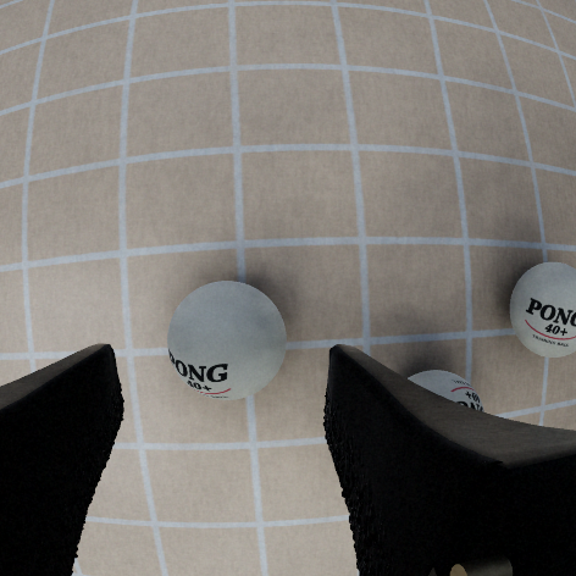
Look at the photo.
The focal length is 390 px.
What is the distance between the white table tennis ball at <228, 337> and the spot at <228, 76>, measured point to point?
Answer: Roughly 11.4 cm
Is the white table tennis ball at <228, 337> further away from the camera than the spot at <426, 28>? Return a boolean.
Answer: False
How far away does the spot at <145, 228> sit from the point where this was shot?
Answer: Roughly 14.5 cm
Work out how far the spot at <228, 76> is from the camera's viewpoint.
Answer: Roughly 15.0 cm
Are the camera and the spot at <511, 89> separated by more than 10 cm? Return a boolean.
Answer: True
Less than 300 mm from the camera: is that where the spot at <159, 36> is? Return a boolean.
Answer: True
